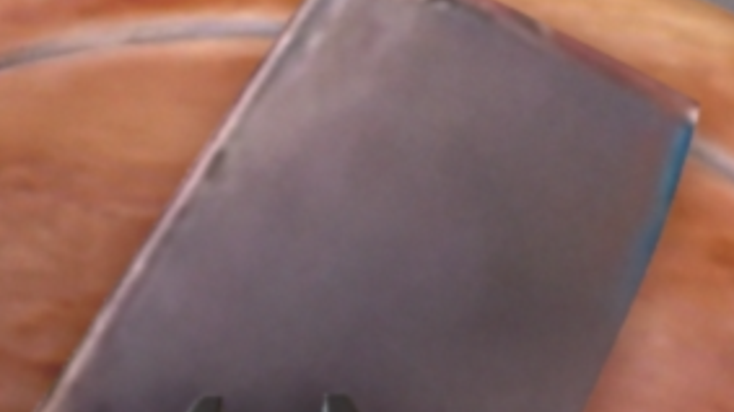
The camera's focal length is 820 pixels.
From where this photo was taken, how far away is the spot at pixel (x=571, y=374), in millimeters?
121
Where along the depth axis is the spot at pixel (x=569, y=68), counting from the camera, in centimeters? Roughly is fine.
14
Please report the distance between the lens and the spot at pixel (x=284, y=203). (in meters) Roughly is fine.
0.12
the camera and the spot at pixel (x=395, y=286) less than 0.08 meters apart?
no
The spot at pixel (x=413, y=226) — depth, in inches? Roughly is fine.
5
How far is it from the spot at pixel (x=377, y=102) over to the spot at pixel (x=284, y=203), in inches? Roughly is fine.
1
